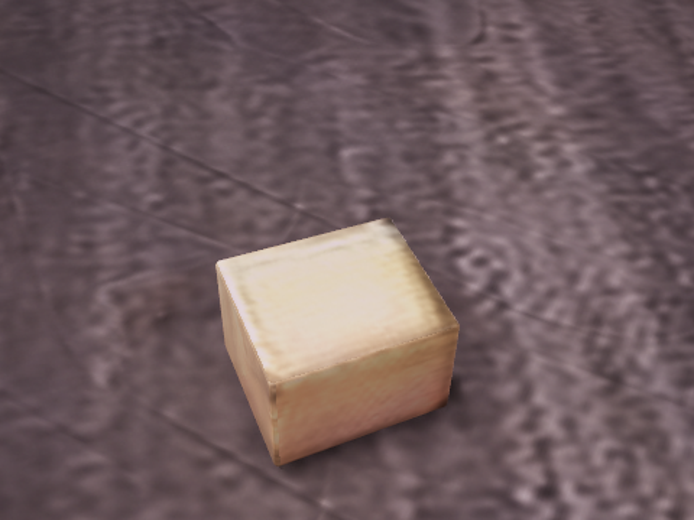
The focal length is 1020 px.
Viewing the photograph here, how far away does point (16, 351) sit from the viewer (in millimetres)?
333

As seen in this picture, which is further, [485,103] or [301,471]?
[485,103]

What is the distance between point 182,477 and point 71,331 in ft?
0.23

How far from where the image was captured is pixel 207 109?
0.42m

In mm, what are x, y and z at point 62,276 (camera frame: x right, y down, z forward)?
(-99, 6, 356)

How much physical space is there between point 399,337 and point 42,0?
27.5cm

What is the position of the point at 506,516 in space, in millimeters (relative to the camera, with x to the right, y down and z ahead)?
(47, 75, 299)

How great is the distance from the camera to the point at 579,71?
0.45m

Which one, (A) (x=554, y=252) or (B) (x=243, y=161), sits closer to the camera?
(A) (x=554, y=252)

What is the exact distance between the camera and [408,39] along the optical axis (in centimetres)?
45.9

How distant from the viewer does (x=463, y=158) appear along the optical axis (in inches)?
15.98

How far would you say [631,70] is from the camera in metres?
0.45

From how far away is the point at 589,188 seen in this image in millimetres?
397

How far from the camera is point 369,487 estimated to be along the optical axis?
0.998ft

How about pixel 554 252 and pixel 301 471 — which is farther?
pixel 554 252

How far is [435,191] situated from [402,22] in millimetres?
112

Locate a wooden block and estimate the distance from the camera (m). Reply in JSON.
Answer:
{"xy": [289, 338], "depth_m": 0.286}

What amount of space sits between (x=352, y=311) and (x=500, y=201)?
11.7 cm
